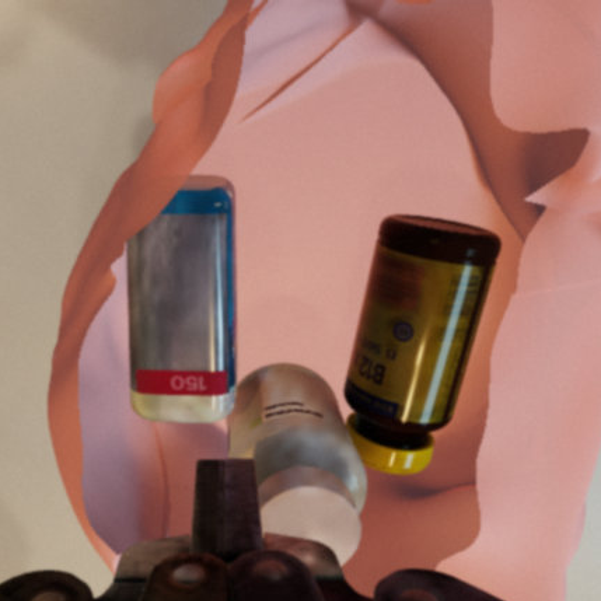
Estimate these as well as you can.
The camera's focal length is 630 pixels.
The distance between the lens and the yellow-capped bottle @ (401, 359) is 25.4 centimetres.
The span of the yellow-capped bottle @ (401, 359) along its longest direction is 9.9 centimetres.
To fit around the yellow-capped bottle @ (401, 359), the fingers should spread 4.7 centimetres.
